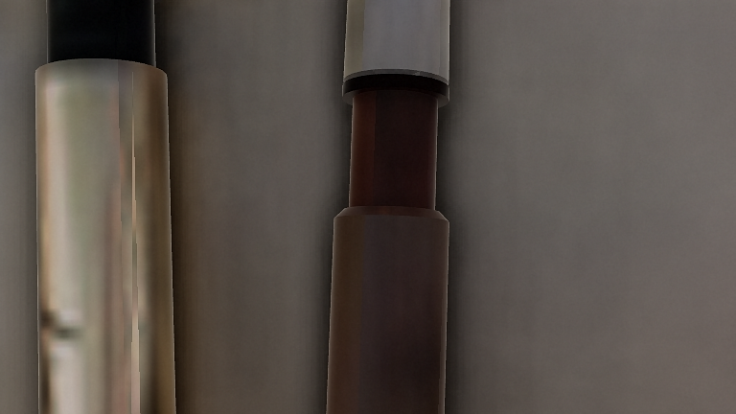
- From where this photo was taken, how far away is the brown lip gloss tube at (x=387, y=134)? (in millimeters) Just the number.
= 100
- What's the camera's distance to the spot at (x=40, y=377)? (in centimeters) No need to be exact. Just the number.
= 10
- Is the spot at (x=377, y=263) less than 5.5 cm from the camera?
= no
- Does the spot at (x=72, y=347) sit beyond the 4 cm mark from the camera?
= yes
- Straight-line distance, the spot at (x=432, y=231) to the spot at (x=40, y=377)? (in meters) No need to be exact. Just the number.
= 0.05
